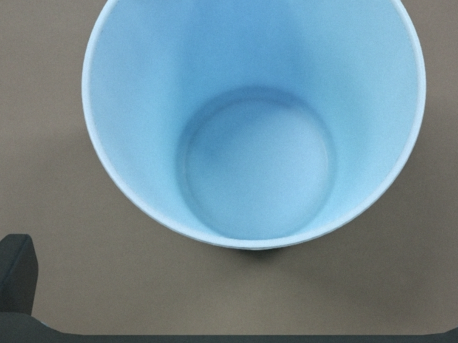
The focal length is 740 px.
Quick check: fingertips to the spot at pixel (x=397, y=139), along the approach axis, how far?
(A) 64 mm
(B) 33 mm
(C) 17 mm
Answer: B
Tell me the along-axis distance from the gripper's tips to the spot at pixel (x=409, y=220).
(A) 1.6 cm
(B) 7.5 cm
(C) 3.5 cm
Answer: B
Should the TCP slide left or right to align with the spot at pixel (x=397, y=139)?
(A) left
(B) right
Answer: B
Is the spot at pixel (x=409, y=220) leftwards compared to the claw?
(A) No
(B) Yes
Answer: A
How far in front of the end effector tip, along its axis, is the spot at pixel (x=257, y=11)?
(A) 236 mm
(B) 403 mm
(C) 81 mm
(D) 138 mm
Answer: C
